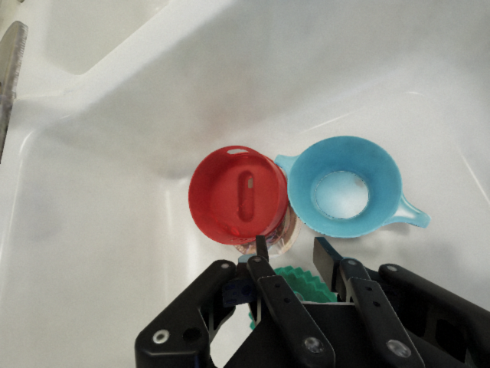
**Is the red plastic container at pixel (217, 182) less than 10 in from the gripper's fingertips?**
yes

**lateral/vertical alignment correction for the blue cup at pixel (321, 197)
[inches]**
I'd say 2.3 in to the right and 0.7 in up.

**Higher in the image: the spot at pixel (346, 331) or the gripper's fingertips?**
The gripper's fingertips are higher in the image.

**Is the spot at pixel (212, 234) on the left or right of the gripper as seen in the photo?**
My answer: left.

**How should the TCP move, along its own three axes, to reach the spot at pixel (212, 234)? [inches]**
The fingertips will meet the spot at pixel (212, 234) after a gripper-frame move of 3.1 in to the left, 1.1 in down and 3.5 in forward.

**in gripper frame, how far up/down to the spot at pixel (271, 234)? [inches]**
In gripper coordinates, the vertical correction needed to align with the spot at pixel (271, 234) is 2.0 in down.

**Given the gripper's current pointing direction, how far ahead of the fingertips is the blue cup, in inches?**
Close to 3.8 in.

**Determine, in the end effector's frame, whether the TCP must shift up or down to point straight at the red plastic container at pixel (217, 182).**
In the gripper's frame, pointing straight at the red plastic container at pixel (217, 182) requires the gripper to move up.

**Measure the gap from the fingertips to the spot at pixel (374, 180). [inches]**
It's 5.2 in.

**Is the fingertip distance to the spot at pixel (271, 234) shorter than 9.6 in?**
yes

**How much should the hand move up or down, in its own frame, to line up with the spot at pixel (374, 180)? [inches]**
For the arm to point straight at the spot at pixel (374, 180), its up/down shift in the gripper frame is 1.7 in up.

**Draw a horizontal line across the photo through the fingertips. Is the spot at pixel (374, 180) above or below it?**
The spot at pixel (374, 180) appears above the fingertips in the photo.

